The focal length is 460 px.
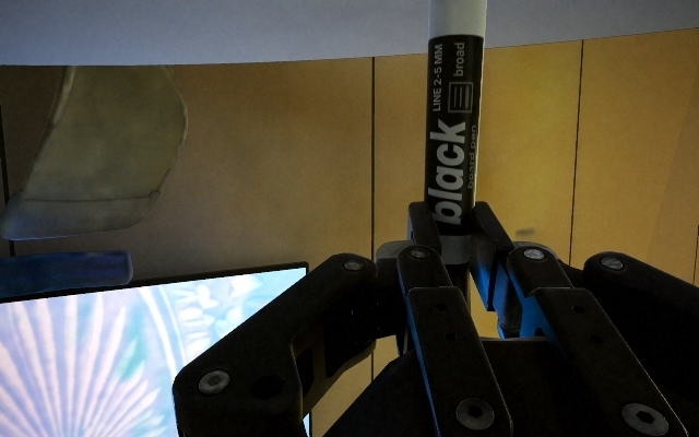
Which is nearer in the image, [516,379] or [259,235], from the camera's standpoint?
[516,379]

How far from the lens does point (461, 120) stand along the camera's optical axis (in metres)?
0.147

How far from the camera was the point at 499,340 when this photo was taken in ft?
0.313

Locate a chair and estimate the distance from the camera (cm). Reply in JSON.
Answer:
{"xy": [141, 122], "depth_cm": 91.2}

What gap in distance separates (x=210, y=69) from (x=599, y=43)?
4.783ft

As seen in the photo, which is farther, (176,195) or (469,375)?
(176,195)

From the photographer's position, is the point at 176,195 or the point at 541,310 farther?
the point at 176,195

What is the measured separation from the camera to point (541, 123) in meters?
1.665

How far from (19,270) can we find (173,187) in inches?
14.25

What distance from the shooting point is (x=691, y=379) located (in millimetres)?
103

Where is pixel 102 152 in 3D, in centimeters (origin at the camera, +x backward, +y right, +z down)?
(-90.1, -48.3, -12.9)

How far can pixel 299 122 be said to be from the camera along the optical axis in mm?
1263

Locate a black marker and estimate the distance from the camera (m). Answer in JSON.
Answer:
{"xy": [457, 166], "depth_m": 0.150}

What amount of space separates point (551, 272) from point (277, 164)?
117.3 cm

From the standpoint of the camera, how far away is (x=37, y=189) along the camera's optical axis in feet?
2.782

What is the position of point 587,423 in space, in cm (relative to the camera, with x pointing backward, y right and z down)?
(-7.4, 3.8, 3.3)

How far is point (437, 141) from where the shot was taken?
0.151 m

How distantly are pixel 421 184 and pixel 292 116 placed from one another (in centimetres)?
46.8

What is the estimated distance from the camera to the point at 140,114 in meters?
0.903
